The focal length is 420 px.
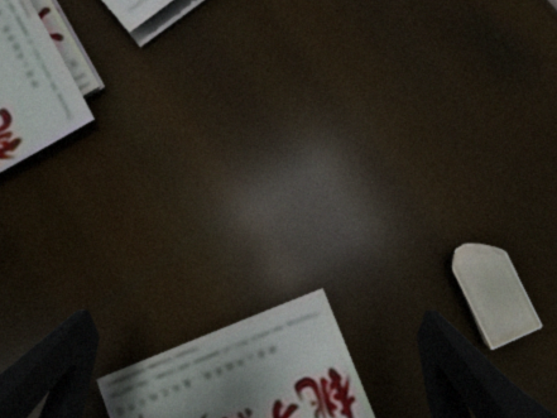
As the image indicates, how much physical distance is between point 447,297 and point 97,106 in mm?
193

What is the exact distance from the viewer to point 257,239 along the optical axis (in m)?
0.20

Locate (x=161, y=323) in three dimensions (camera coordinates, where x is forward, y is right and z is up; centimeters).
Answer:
(19.4, -5.5, -5.4)

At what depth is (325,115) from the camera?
207mm

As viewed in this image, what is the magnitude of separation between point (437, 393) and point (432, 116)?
13.7cm

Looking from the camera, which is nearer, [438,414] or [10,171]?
[438,414]

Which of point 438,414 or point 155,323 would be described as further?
point 155,323

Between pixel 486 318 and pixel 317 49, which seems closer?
pixel 486 318

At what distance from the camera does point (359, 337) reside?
19.3cm

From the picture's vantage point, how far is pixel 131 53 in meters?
0.21

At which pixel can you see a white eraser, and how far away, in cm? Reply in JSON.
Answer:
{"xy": [489, 278], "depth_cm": 18.6}

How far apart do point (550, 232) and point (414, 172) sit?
6.9 cm

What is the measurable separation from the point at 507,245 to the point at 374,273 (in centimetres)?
6.4

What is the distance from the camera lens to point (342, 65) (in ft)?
0.69

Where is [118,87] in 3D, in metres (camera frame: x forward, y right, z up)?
(0.209, -0.081, 0.061)

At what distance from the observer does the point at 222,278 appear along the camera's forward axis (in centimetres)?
19.7

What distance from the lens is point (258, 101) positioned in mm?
208

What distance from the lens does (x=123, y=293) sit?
0.642 ft
